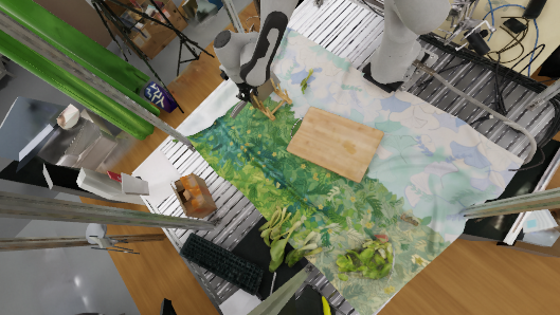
(1) Okay, the black keyboard seen at (213, 263) versus the wooden rack seen at (280, 92): which one's closer to the camera?
Solution: the black keyboard
(2) What's the depth to the wooden cutting board seen at (342, 142)?
Solution: 1.02 m
(3) Any idea how far the wooden rack seen at (280, 92) is from the black keyboard seen at (213, 263)?
Solution: 0.83 m
(4) So how far away from us is the surface at (543, 168) in this picture?
Solution: 1.24 m
(5) How far away does the patterned tablecloth seen at (421, 150) sit from the point where this was shot?
Solution: 0.96 m
(6) Next, the distance between the patterned tablecloth seen at (421, 150) and the wooden cutting board seen at (342, 142).
Solution: 0.30 m
(7) What distance is the surface at (167, 248) from the camera at?
Solution: 1.83 m
